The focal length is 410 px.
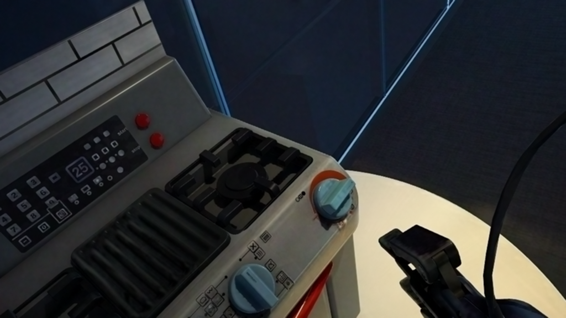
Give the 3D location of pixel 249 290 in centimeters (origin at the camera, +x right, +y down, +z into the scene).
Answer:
(-2.8, 10.8, 33.7)

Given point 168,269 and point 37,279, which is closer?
point 168,269

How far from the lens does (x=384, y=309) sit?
2.203ft

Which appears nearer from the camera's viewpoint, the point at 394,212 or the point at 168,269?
the point at 168,269

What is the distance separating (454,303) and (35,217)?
0.383 m

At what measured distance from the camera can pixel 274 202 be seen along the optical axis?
1.295 ft

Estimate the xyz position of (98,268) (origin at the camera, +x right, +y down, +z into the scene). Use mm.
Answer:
(-166, 99, 370)

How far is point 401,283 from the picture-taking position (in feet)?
1.300

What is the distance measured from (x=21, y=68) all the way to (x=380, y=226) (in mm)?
635

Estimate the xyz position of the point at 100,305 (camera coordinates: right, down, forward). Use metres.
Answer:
(-0.153, 0.122, 0.343)

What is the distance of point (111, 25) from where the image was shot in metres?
0.438

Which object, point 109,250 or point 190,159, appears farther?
point 190,159

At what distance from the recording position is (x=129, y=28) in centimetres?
45.3

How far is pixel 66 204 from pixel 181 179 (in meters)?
0.117

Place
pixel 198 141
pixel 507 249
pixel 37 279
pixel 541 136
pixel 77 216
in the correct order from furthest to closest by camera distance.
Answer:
pixel 507 249 > pixel 198 141 > pixel 77 216 > pixel 37 279 > pixel 541 136

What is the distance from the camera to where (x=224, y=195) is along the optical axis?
423 mm

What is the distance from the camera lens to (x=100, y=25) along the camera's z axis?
429mm

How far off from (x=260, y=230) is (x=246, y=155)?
0.448 ft

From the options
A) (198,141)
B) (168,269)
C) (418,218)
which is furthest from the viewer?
(418,218)

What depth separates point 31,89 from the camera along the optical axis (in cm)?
39.9

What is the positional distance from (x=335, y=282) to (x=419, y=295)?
0.203 m

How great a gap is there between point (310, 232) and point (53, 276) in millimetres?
241

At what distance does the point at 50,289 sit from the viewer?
367mm
